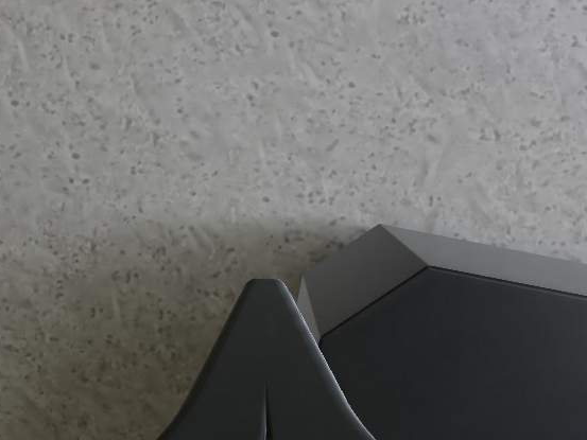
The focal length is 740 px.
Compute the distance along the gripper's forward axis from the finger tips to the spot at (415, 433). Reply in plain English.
The remaining forward travel before the fingers are even with the spot at (415, 433) is 0.247 meters.
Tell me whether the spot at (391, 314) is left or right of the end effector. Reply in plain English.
Aligning the TCP with the spot at (391, 314) requires a shift to the right.
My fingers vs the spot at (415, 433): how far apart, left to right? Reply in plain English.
I need to move sideways to line up with the spot at (415, 433), and the move is 0.102 meters right.
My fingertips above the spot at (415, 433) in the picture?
Yes.
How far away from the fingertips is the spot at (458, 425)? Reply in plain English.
From the fingertips, the distance to the spot at (458, 425) comes to 0.448 meters.
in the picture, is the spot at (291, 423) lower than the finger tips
Yes.
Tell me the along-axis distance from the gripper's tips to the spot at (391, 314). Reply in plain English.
The approach-axis offset between the TCP and the spot at (391, 314) is 0.287 meters.
